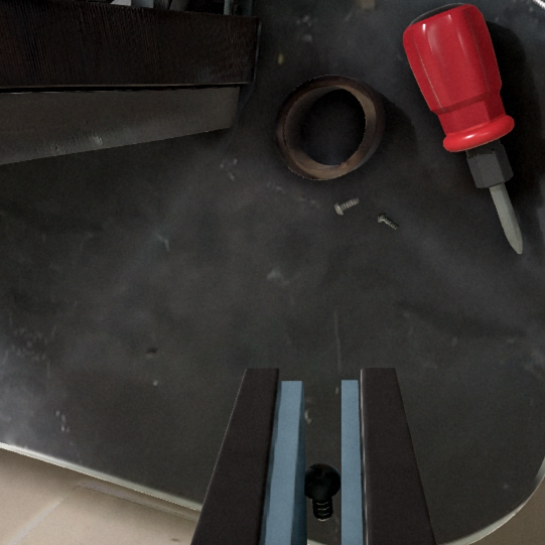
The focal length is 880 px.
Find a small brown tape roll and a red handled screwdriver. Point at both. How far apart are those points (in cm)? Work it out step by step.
Small brown tape roll: at (294, 106), depth ≈ 33.3 cm
Red handled screwdriver: at (465, 98), depth ≈ 31.1 cm
Gap across the image ≈ 6.1 cm
Depth gap = 33.3 - 31.1 = 2.2 cm
Straight-line distance = √(gap across the image² + depth gap²) = √(6.1² + 2.2²) = 6.5 cm
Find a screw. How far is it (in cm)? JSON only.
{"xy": [322, 482], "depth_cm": 10.8}
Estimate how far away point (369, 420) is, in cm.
9.8
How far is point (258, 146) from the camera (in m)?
0.356
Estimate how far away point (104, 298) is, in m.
0.381
